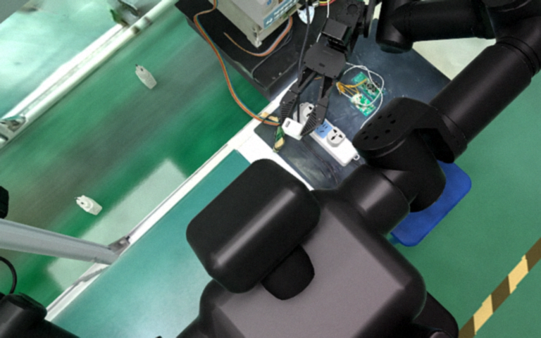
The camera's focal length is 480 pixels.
Operator: Tell me the distance from the camera to the socket adapter at (334,134).
Robot: Roughly 43.5 in.
Operator: Depth reading at the green circuit board at (368,87)?
Robot: Around 46.9 in.
Operator: Which object lies further away from the lens, the white charger at (292,125) or the spot at (372,94)?
Robot: I think the spot at (372,94).
Operator: What depth does the camera see the spot at (471,110) at?
Robot: I'd say 26.3 in.
Operator: Can you tell how far the spot at (242,59) is from the camera?
Robot: I'd say 44.9 in.
Operator: Which is further into the scene, the spot at (400,170) or the spot at (278,149)?
Robot: The spot at (278,149) is the more distant one.
